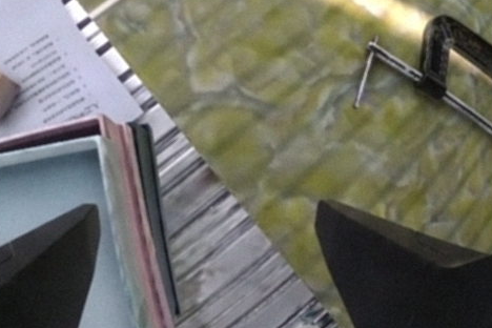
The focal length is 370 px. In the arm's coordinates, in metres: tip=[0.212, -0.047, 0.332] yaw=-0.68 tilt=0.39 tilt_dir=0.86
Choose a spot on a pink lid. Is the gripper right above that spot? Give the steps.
Pink lid: at (144, 228)
Spot straight below the gripper: (185, 189)
Error right in the picture ≈ -0.028 m
Error up in the picture ≈ -0.016 m
Picture right, in the arm's axes = (cos(yaw), sin(yaw)) = (cos(-0.68), sin(-0.68)) = (0.778, -0.629)
Picture up, in the arm's axes = (-sin(yaw), cos(yaw)) = (0.629, 0.778)
Move = error right × picture right + error up × picture up = -0.028 × (0.778, -0.629) + (-0.016) × (0.629, 0.778) = (-0.032, 0.005) m
Goal = tip + move = (0.212, -0.047) + (-0.032, 0.005) = (0.180, -0.042) m
Distance to move = √((-0.032)² + 0.005²) = 0.032 m
Lined up (within 0.02 m)? 0.032 ≥ 0.02, so no
